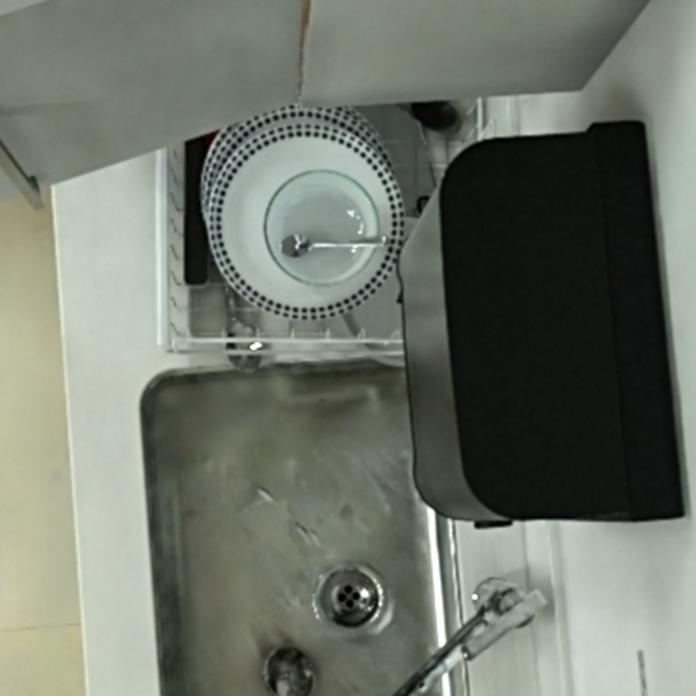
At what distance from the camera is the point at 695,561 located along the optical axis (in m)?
1.204

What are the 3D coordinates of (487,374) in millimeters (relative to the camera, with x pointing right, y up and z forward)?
(123, -24, 1197)

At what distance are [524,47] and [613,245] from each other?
0.759ft

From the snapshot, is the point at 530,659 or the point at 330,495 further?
the point at 330,495

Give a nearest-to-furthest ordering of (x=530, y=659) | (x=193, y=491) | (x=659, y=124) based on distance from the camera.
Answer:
(x=659, y=124) < (x=530, y=659) < (x=193, y=491)

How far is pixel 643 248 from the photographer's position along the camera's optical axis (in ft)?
4.014

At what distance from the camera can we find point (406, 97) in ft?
4.761

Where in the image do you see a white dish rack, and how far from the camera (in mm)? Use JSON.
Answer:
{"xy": [367, 326], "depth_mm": 1910}

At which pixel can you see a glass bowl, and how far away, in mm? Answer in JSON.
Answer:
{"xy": [304, 202], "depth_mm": 1835}

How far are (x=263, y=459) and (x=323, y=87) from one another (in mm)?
767

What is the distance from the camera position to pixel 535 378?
1.200m

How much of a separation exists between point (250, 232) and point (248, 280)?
66 mm

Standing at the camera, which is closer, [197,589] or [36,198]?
[36,198]

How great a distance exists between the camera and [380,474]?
6.663 ft

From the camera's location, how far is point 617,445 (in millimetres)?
1198

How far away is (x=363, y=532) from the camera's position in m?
2.020

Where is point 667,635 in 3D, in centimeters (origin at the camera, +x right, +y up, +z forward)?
(30.9, -27.8, 130.3)

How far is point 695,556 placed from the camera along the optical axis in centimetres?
120.3

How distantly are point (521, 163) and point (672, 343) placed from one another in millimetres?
212
